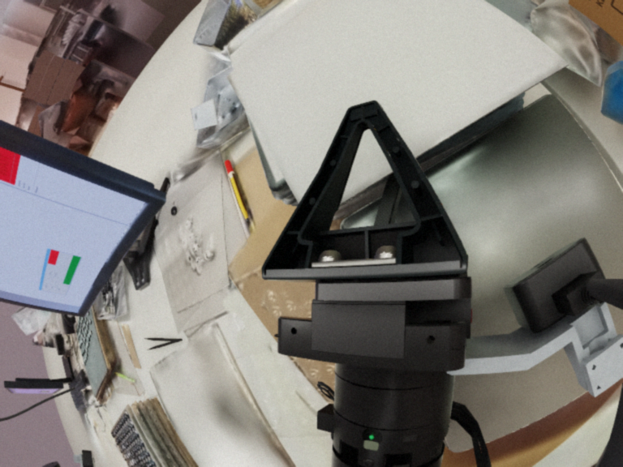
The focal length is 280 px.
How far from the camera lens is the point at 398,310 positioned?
0.243 ft

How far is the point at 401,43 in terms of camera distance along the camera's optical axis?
0.15 metres

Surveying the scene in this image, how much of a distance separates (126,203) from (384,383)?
33.8 centimetres

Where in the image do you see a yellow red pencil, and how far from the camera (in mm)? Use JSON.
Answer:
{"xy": [237, 194], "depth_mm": 342}

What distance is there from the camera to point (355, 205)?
24.9 centimetres

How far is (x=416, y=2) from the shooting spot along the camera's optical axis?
0.14 metres

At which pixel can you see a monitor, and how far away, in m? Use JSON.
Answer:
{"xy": [64, 259], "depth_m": 0.317}

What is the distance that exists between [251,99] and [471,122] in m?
0.16

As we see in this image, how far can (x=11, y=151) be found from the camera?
0.514 ft

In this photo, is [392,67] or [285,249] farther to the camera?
[392,67]

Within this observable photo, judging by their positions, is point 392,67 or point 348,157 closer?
point 348,157

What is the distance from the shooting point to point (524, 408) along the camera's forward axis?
0.13 metres

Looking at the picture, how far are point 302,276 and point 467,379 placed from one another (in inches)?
6.27

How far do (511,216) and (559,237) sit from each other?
4.0 centimetres

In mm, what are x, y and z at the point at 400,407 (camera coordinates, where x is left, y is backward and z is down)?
(-33, -88, 66)

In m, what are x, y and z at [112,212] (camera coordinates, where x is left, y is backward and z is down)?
(0.253, -0.293, -0.027)

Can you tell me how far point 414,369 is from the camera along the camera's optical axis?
0.07m

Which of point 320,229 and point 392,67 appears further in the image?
point 392,67

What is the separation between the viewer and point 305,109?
0.18 meters
